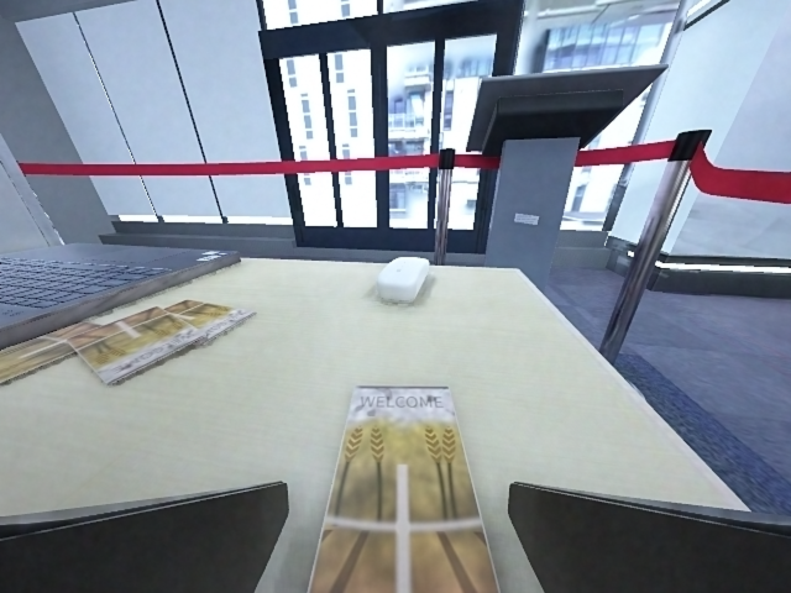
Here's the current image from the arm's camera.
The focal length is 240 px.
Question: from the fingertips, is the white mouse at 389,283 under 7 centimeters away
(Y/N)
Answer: N

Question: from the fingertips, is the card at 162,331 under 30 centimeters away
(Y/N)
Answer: Y

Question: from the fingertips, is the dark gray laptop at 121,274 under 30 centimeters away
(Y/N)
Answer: N

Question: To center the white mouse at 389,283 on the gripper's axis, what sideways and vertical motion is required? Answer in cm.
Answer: left: 0.6 centimeters / up: 5.7 centimeters

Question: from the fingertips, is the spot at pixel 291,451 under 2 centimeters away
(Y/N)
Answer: N

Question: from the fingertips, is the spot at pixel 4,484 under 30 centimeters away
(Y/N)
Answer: Y

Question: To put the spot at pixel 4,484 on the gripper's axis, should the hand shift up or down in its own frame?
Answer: down

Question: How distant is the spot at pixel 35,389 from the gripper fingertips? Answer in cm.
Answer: 21.9 centimeters

